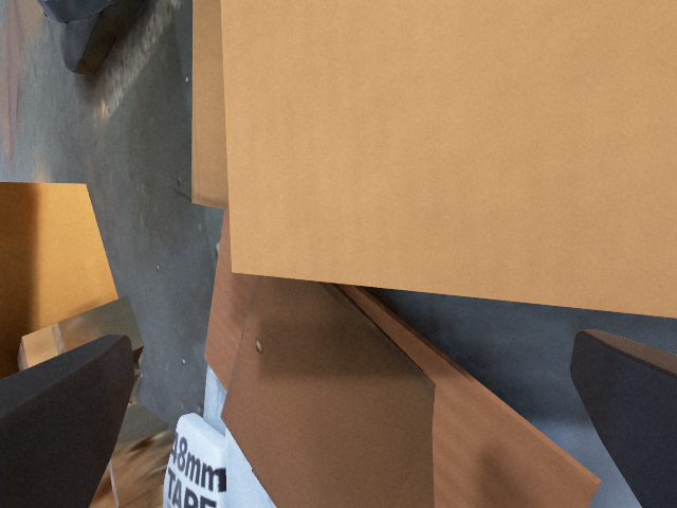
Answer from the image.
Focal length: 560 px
Camera-wise, the spot at column 633, row 193 or the spot at column 257, row 151, which is closer?

the spot at column 633, row 193

So how far away from us is the spot at column 491, row 250 in this picture in cm?

14.4 cm

Which is nearer to the camera, would you say: the spot at column 46, row 471 or the spot at column 461, row 362?

the spot at column 46, row 471

